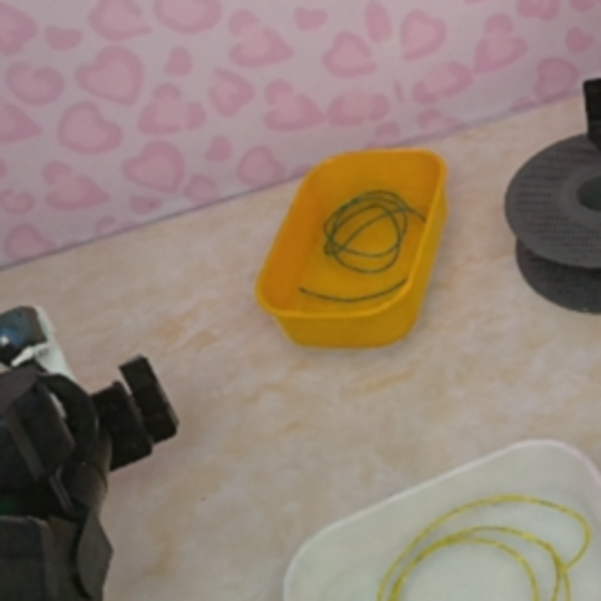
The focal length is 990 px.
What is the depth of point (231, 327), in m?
1.026
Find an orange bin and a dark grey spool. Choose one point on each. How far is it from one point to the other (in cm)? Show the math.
Orange bin: at (293, 240), depth ≈ 103.7 cm
Dark grey spool: at (597, 255), depth ≈ 89.5 cm
Gap in the image plane ≈ 29.8 cm
Depth gap = 103.7 - 89.5 = 14.2 cm
Straight-line distance = √(gap in the image plane² + depth gap²) = √(29.8² + 14.2²) = 33.0 cm
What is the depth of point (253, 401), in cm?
94.3
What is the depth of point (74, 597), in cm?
58.3
